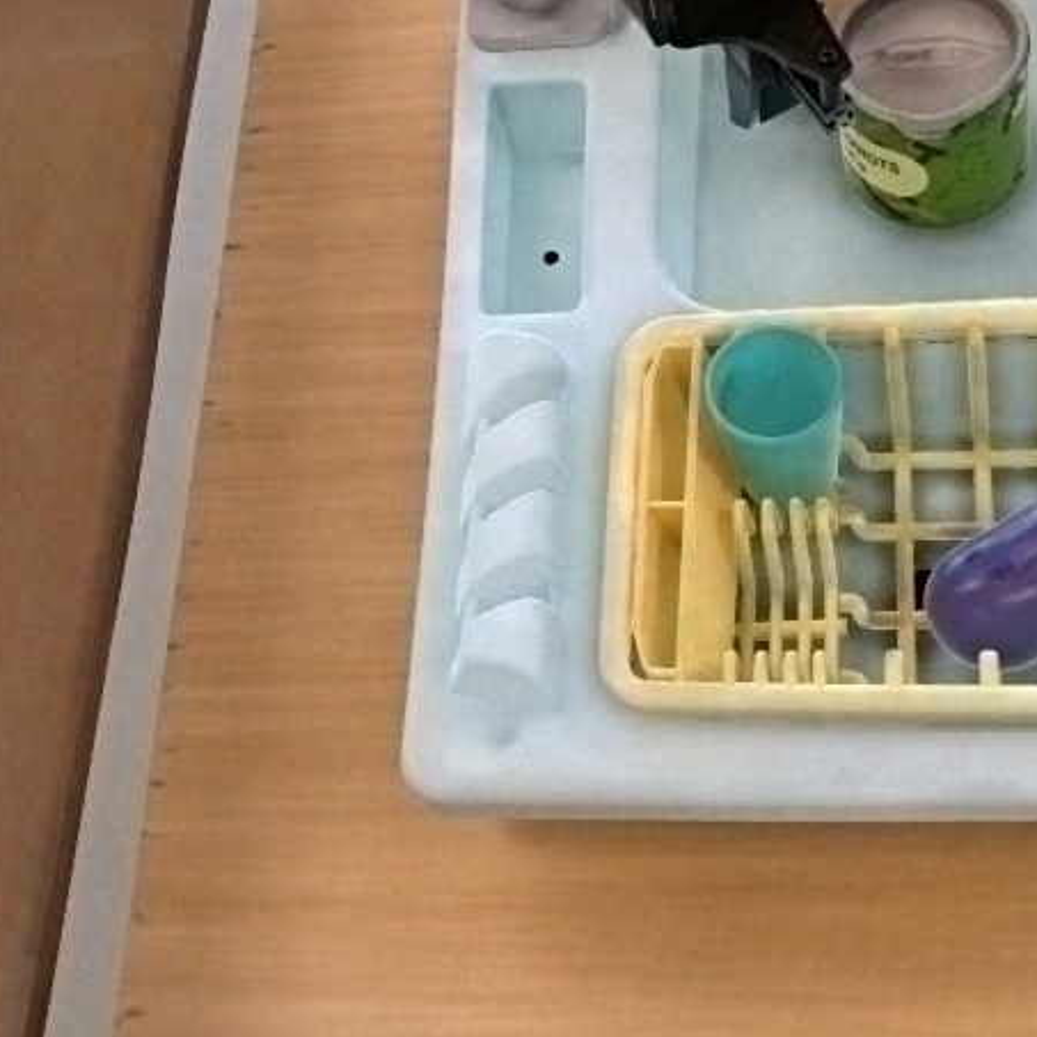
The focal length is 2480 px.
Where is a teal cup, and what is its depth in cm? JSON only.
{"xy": [751, 371], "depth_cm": 75.1}
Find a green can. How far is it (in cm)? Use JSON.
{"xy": [896, 188], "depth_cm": 82.7}
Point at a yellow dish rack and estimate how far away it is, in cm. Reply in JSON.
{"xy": [694, 653], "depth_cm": 70.7}
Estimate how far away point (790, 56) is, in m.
0.731
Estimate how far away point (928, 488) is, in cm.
78.0
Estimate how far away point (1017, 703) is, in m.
0.669
